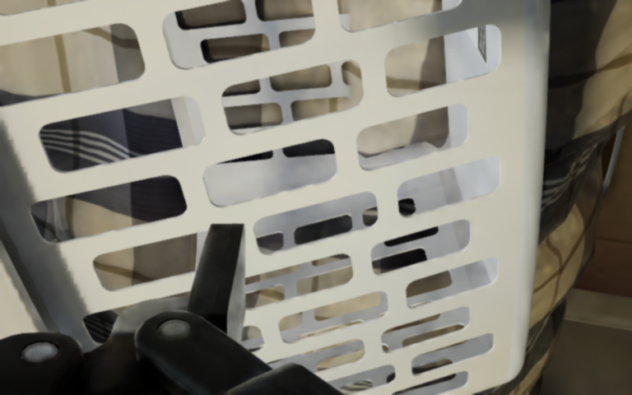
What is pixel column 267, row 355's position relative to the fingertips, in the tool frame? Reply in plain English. Should be 4.9 cm to the left, 15.3 cm down and 17.6 cm forward.
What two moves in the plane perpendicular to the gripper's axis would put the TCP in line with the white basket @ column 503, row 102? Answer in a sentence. The alignment correction needed for the white basket @ column 503, row 102 in the gripper's own frame is 5.8 cm to the right and 1.4 cm down.
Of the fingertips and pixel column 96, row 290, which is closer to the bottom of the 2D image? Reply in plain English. Pixel column 96, row 290 is closer to the bottom edge than the fingertips.
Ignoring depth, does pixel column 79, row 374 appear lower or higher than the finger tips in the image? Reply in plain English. Pixel column 79, row 374 is lower in the image.
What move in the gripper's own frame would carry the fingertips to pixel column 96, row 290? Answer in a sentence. 12.4 cm to the left, 9.5 cm down and 14.5 cm forward to get there.
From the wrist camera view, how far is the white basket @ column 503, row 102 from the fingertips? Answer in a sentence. That's about 17.5 cm.
